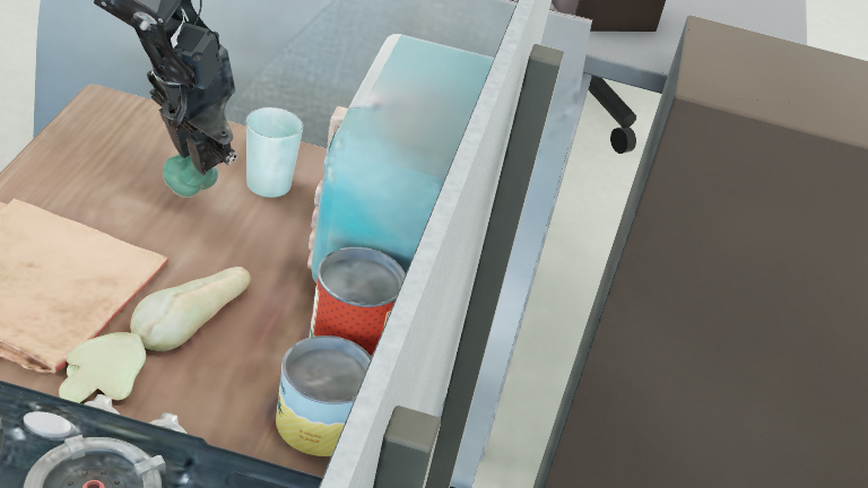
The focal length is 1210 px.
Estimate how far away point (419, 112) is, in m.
0.955
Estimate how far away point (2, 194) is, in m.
1.035
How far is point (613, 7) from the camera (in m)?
1.378
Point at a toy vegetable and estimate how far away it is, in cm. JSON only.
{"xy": [155, 329], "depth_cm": 89.6}
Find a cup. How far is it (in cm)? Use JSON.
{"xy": [275, 162], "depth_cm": 106.7}
